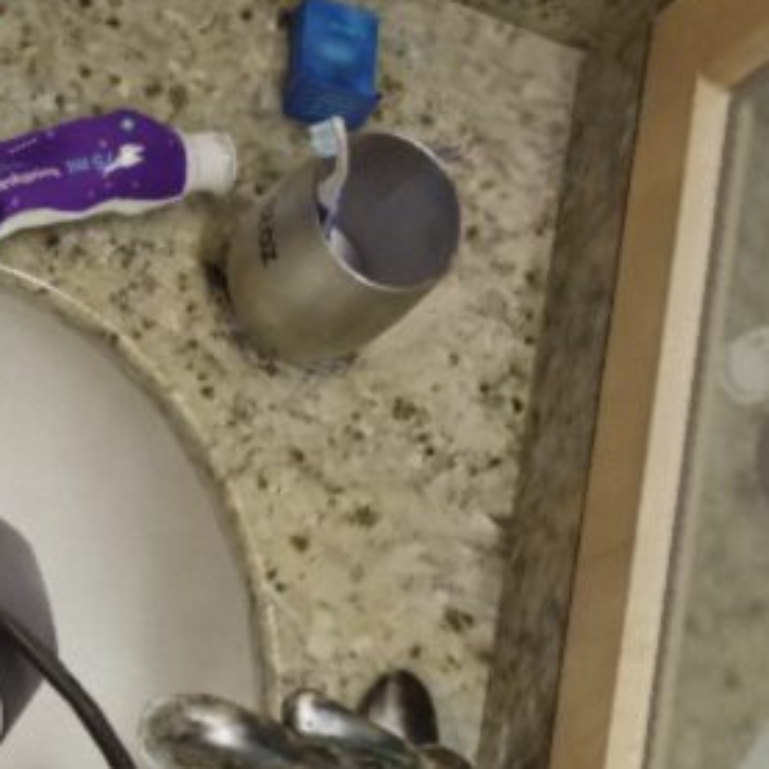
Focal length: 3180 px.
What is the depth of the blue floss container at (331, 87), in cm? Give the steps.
Real size ≈ 4.3 cm
Edges: (289, 57), (374, 70)
Size in the image = √((374 − 289)² + (70 − 57)²) = 86 px
Distance from the camera = focal length × real size ÷ size in the image = 3180 × 4.3 ÷ 86 = 159.0 cm
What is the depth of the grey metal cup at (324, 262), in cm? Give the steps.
Real size ≈ 12.1 cm
Edges: (247, 329), (441, 163)
Size in the image = √((441 − 247)² + (329 − 163)²) = 255 px
Distance from the camera = focal length × real size ÷ size in the image = 3180 × 12.1 ÷ 255 = 150.9 cm
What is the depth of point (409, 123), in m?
1.593
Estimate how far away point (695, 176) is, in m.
1.483
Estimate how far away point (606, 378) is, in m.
1.505
